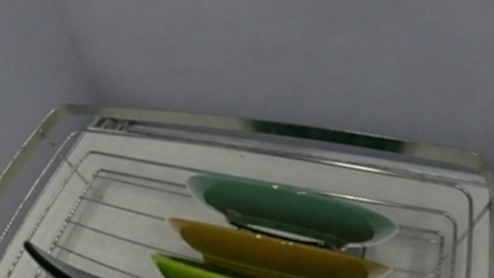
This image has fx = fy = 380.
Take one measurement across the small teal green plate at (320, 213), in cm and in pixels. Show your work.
Actual span ≈ 13.1 cm
Edge pixels: (190, 192), (391, 236)
Apparent span = √((391 − 190)² + (236 − 192)²) = 206 px
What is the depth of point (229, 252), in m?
0.191
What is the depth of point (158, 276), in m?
0.336
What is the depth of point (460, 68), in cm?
31.3
